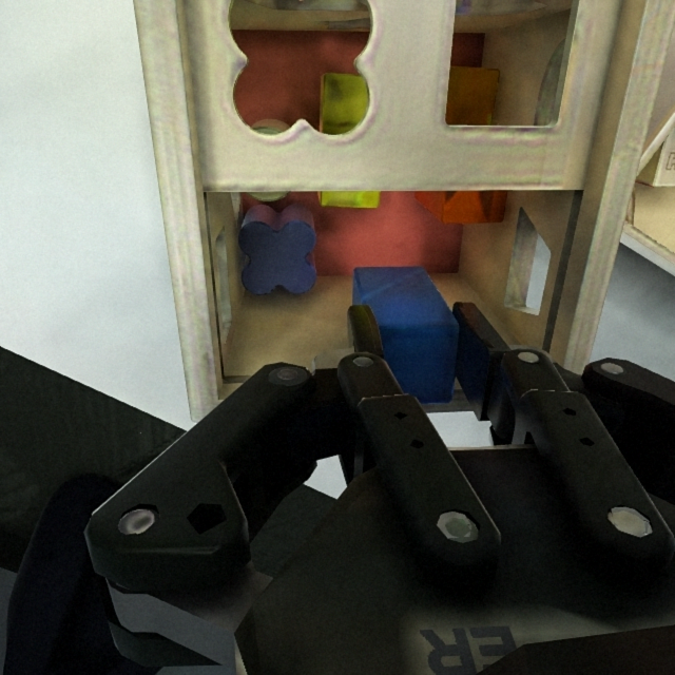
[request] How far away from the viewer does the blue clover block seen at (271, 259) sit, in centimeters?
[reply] 24.3 centimeters
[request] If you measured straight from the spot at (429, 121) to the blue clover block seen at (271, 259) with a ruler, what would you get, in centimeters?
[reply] 11.1 centimeters
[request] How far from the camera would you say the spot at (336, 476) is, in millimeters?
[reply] 375 millimeters
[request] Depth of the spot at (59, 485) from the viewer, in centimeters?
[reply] 126.2 centimeters
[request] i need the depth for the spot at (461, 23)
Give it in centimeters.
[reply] 21.1 centimeters
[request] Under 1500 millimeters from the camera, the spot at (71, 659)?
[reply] yes
